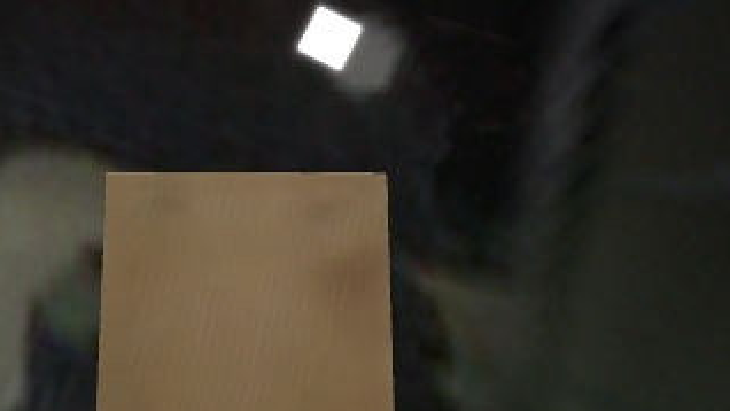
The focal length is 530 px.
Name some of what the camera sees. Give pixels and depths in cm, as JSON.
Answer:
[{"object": "small light wooden block", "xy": [230, 370], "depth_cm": 11.0}]

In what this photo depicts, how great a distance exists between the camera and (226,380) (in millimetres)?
109

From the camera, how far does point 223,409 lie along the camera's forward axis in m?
0.109

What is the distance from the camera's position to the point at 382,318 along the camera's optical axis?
11.5 cm

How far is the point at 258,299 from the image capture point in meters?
0.111

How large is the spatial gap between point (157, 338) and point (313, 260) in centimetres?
3.6

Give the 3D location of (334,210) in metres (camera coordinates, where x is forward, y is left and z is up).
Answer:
(0.114, 0.007, -0.002)

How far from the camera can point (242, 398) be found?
110 millimetres

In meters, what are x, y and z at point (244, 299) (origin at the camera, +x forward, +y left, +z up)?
(0.110, 0.025, -0.020)

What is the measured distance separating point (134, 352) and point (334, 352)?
4.1 cm

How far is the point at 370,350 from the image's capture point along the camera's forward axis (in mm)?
115

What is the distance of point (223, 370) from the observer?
10.9cm

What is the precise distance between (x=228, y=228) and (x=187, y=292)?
0.63 inches

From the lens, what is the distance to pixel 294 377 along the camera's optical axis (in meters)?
0.112

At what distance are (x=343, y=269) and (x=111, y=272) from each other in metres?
0.049
